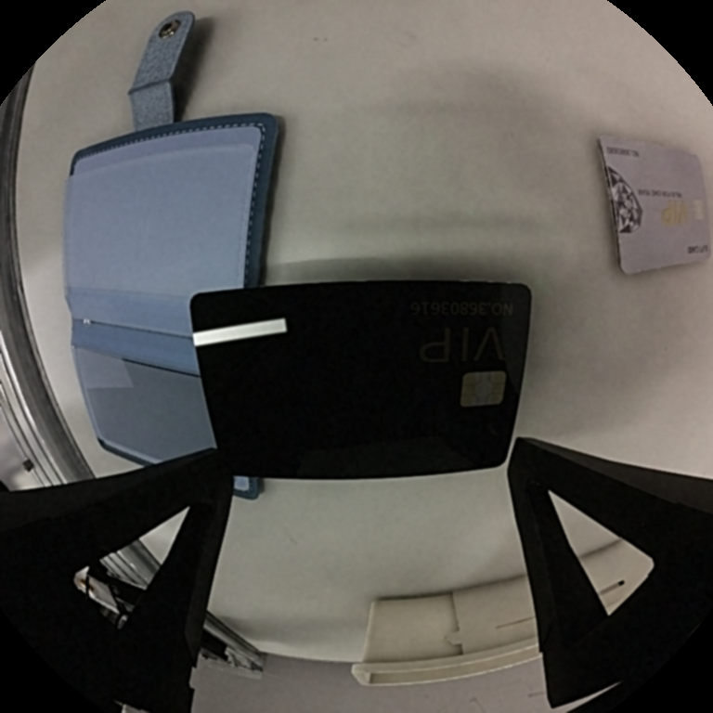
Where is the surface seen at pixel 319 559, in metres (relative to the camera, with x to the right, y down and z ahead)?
(-0.022, 0.122, 0.151)

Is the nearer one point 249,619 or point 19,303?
point 19,303

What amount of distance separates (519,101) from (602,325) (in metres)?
0.091

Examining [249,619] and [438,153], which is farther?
[249,619]

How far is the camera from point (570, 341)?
0.096 meters

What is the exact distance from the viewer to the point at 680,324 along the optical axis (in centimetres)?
8.8

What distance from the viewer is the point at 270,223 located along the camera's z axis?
0.087 metres

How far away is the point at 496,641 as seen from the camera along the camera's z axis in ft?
0.385

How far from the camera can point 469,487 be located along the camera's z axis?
0.124 m

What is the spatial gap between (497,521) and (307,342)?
144mm

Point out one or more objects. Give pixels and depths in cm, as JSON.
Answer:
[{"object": "silver grey gift card", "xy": [650, 222], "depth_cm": 7.1}, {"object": "black card", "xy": [460, 352], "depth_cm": 7.0}, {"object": "white rectangular bin", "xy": [486, 633], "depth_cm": 12.6}, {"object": "blue card holder", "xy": [132, 225], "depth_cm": 7.7}]

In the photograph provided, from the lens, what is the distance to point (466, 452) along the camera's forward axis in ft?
0.256

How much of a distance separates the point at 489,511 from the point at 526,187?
146 millimetres

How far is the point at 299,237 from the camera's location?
8.8 cm

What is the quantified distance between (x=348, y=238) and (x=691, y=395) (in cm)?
22.3

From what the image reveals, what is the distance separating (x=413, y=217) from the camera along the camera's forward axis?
85mm

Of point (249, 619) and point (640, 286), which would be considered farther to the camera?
point (249, 619)

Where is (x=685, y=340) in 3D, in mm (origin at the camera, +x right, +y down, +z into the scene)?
(177, -9, 91)
